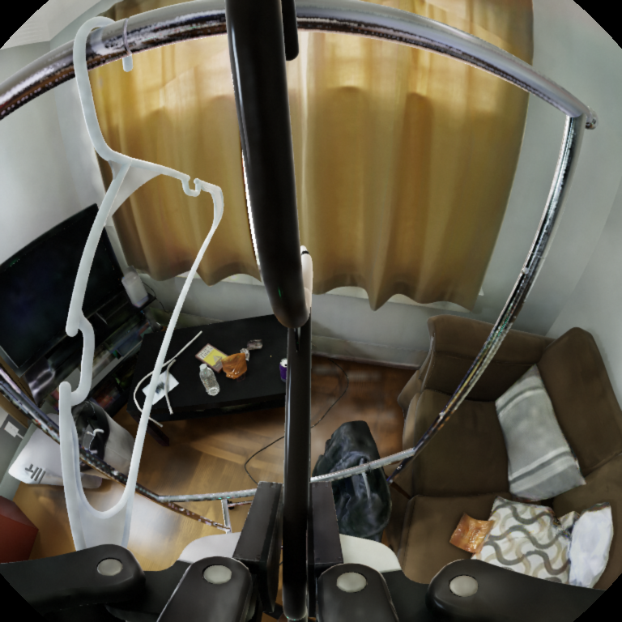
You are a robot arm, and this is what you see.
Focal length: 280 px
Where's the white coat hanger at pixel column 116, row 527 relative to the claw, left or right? Left.
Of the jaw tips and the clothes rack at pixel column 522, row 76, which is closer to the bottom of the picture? The jaw tips are closer to the bottom edge than the clothes rack at pixel column 522, row 76.
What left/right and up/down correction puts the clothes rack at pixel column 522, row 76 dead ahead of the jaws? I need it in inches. 6.7 inches right and 9.8 inches up to line up with the clothes rack at pixel column 522, row 76.
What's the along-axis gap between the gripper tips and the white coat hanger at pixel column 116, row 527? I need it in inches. 1.0 inches ahead.
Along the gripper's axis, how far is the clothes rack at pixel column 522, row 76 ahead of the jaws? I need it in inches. Approximately 1.0 inches.
